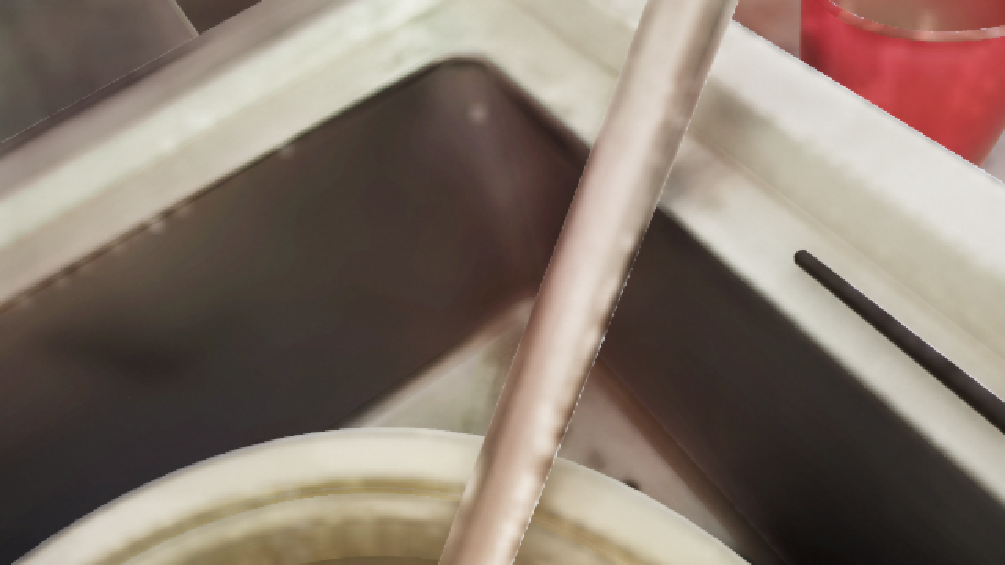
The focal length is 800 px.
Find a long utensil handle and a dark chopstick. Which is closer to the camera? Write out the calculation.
Long utensil handle: pixel (682, 57), depth: about 23.8 cm
Dark chopstick: pixel (955, 379), depth: about 19.8 cm
Comparison: 19.8 < 23.8
Closer: dark chopstick
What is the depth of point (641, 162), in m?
0.24
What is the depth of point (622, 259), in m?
0.24
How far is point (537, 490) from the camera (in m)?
0.24
